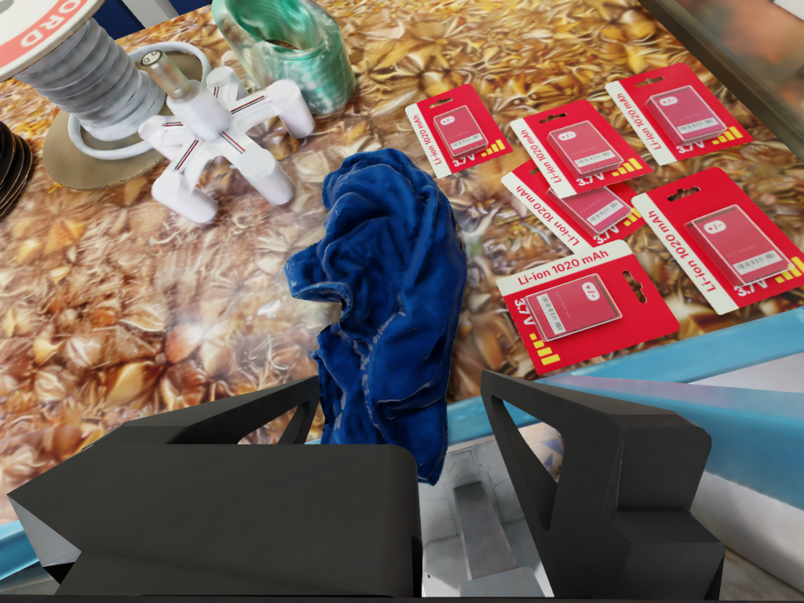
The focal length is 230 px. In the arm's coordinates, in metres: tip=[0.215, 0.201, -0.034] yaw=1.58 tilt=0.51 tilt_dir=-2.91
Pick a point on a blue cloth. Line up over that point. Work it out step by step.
Blue cloth: at (399, 267)
Spot straight below the gripper: (405, 380)
Gap right in the image ≈ -0.003 m
Gap up in the image ≈ 0.079 m
Image right, in the arm's axes = (cos(yaw), sin(yaw)) = (cos(1.58), sin(1.58)) = (-0.009, 1.000)
Image up, in the arm's axes = (-sin(yaw), cos(yaw)) = (-1.000, -0.009)
Move = gap right × image right + gap up × image up = -0.003 × (-0.009, 1.000) + 0.079 × (-1.000, -0.009) = (-0.079, -0.004) m
Goal = tip + move = (0.215, 0.201) + (-0.079, -0.004) = (0.136, 0.197) m
Distance to move = √((-0.079)² + (-0.004)²) = 0.079 m
Lined up before moving (within 0.02 m)? 0.079 ≥ 0.02, so no
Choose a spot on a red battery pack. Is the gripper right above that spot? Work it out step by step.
Red battery pack: at (571, 160)
Spot straight below the gripper: (405, 380)
Gap right in the image ≈ 0.147 m
Gap up in the image ≈ 0.184 m
Image right, in the arm's axes = (cos(yaw), sin(yaw)) = (cos(1.58), sin(1.58)) = (-0.009, 1.000)
Image up, in the arm's axes = (-sin(yaw), cos(yaw)) = (-1.000, -0.009)
Move = gap right × image right + gap up × image up = 0.147 × (-0.009, 1.000) + 0.184 × (-1.000, -0.009) = (-0.185, 0.145) m
Goal = tip + move = (0.215, 0.201) + (-0.185, 0.145) = (0.030, 0.346) m
Distance to move = √((-0.185)² + 0.145²) = 0.235 m
Lined up (within 0.02 m)? 0.235 ≥ 0.02, so no
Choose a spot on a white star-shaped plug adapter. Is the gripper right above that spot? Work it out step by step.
White star-shaped plug adapter: at (224, 117)
Spot straight below the gripper: (405, 380)
Gap right in the image ≈ -0.180 m
Gap up in the image ≈ 0.251 m
Image right, in the arm's axes = (cos(yaw), sin(yaw)) = (cos(1.58), sin(1.58)) = (-0.009, 1.000)
Image up, in the arm's axes = (-sin(yaw), cos(yaw)) = (-1.000, -0.009)
Move = gap right × image right + gap up × image up = -0.180 × (-0.009, 1.000) + 0.251 × (-1.000, -0.009) = (-0.249, -0.182) m
Goal = tip + move = (0.215, 0.201) + (-0.249, -0.182) = (-0.034, 0.019) m
Distance to move = √((-0.249)² + (-0.182)²) = 0.308 m
Lined up (within 0.02 m)? 0.308 ≥ 0.02, so no
